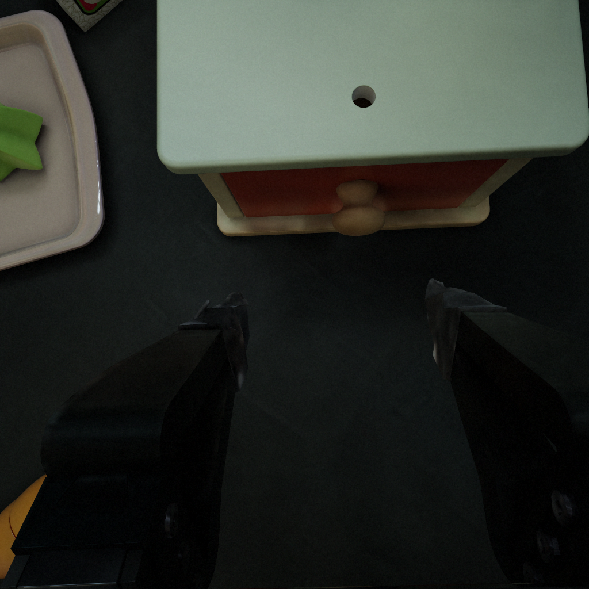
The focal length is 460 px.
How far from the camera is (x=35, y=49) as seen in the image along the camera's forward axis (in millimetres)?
282

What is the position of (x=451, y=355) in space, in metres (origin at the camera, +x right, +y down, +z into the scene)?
(0.043, 0.017, 0.126)

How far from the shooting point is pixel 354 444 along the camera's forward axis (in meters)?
0.252

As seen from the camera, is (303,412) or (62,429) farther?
(303,412)

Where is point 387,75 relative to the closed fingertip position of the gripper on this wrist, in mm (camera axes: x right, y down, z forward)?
(20, -78, 10)

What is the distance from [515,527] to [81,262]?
9.89 inches

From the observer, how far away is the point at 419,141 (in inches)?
6.25

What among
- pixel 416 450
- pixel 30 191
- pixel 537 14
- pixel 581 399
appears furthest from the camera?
pixel 30 191

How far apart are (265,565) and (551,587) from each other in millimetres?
218

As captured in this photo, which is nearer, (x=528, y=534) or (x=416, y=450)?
(x=528, y=534)

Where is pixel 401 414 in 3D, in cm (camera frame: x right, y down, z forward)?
(5.9, 6.5, 25.2)

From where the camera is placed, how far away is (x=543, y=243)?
259mm

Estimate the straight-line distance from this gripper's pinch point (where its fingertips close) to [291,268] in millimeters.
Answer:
114

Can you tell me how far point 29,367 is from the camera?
10.41 inches

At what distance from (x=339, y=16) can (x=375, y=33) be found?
0.56 inches

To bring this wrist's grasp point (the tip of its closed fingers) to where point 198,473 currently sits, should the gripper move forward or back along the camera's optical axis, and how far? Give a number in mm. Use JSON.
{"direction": "back", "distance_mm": 43}

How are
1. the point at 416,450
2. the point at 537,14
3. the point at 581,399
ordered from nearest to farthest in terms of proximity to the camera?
1. the point at 581,399
2. the point at 537,14
3. the point at 416,450

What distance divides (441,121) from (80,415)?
0.143 meters

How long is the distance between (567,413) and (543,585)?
25mm

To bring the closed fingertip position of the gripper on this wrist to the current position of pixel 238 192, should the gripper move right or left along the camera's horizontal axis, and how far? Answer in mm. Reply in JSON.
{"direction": "left", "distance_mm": 39}

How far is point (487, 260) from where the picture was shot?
0.849 ft

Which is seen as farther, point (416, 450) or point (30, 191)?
point (30, 191)

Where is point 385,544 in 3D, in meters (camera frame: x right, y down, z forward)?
(0.048, 0.133, 0.246)

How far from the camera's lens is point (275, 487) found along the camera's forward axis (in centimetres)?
25.1

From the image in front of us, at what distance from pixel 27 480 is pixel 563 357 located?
27.8 centimetres

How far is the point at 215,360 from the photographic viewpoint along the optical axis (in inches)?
4.39

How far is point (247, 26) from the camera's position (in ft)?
0.545
